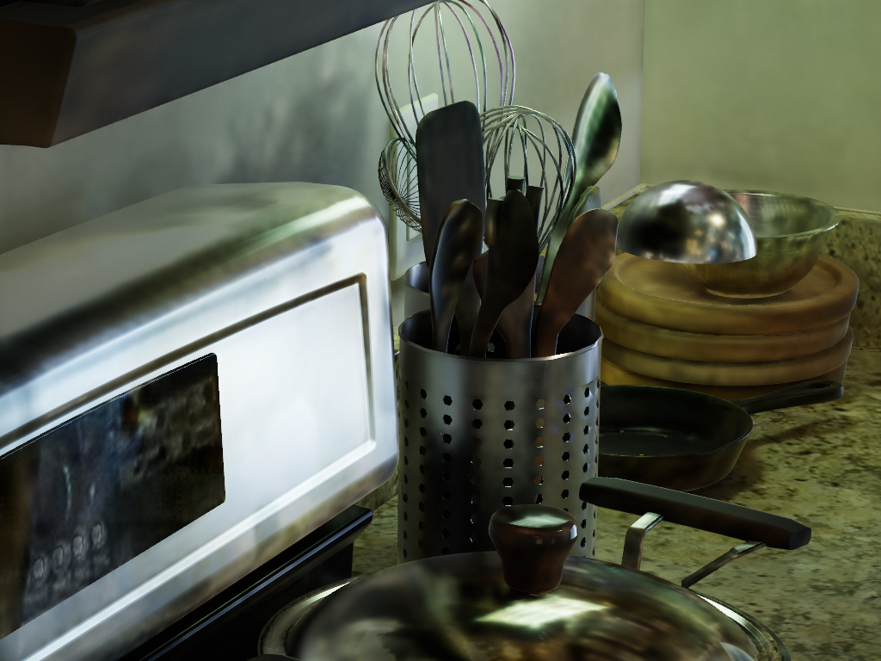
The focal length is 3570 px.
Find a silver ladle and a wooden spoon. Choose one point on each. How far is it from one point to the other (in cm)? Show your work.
Silver ladle: at (717, 228), depth ≈ 218.1 cm
Wooden spoon: at (577, 245), depth ≈ 215.9 cm
Offset across the image ≈ 8.7 cm
Depth offset = 218.1 - 215.9 = 2.2 cm
Total distance = √(offset across the image² + depth offset²) = √(8.7² + 2.2²) = 9.0 cm
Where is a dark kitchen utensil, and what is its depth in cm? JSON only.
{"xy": [515, 209], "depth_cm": 197.5}
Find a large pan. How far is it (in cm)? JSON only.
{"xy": [637, 502], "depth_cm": 199.8}
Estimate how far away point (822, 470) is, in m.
2.44
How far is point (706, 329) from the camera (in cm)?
254.4
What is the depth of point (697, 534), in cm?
231.6
